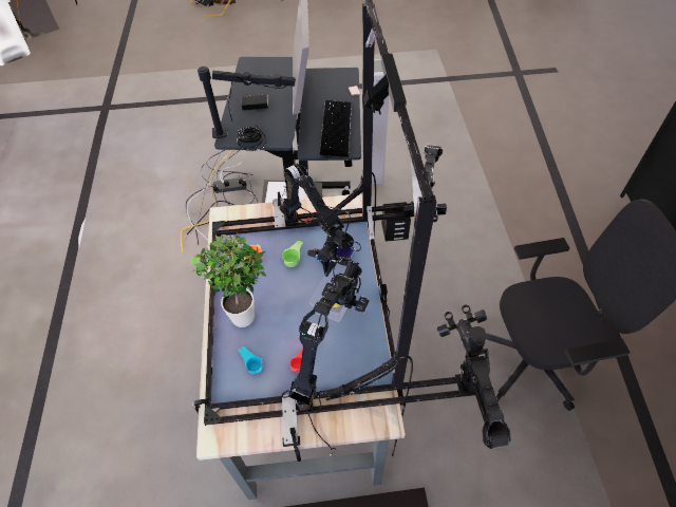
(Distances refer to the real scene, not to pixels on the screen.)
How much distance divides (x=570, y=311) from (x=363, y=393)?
1.26 m

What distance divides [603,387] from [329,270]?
5.824ft

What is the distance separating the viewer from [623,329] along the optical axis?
7.929 feet

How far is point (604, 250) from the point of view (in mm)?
2502

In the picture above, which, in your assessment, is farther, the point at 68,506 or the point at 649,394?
the point at 649,394

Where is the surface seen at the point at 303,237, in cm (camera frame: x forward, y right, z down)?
(250.0, -16.3, -7.8)

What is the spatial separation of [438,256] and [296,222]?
1304 mm

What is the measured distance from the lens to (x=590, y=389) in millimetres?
2896

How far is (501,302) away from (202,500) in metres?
1.80

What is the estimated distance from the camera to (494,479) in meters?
2.63

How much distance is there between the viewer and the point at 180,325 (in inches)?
125.95

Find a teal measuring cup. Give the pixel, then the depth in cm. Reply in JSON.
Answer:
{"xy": [251, 368], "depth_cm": 210.1}

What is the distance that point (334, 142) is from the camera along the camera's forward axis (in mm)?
2773

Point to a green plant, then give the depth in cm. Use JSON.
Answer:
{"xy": [233, 299], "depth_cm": 216.3}

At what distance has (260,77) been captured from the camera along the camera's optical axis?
8.114 ft

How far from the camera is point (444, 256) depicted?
3.46 meters

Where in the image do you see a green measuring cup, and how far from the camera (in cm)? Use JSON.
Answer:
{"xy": [292, 261], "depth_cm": 241.4}

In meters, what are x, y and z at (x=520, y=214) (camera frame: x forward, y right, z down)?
(3.663, 1.269, -0.269)

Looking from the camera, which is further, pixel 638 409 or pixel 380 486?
pixel 638 409

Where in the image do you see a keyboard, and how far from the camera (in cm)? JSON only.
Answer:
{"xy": [333, 129], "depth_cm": 281.8}

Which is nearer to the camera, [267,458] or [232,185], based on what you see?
[267,458]
